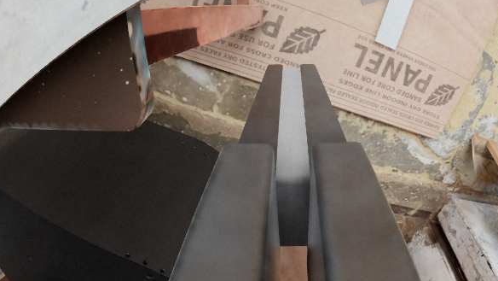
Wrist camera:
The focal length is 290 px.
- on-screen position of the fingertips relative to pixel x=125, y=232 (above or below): above
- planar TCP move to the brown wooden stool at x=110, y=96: left 7.6cm; down 0.7cm
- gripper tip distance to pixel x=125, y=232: 33.2cm
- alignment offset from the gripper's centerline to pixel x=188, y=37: left 9.2cm; down 1.8cm
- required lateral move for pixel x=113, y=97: left
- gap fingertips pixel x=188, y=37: 19.0cm
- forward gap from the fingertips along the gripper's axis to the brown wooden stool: 1.5cm
